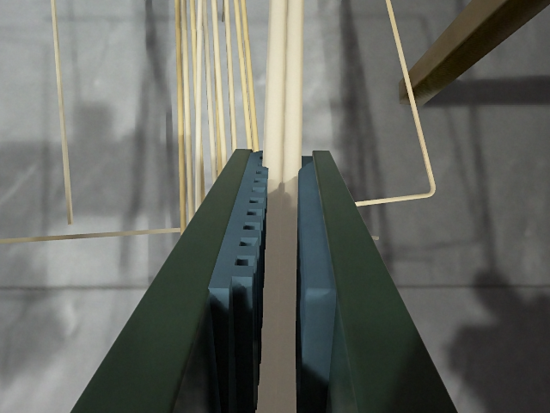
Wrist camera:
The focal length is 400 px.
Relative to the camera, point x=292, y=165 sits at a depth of 7 cm.
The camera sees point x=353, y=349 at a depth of 3 cm.
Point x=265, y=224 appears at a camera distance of 7 cm.
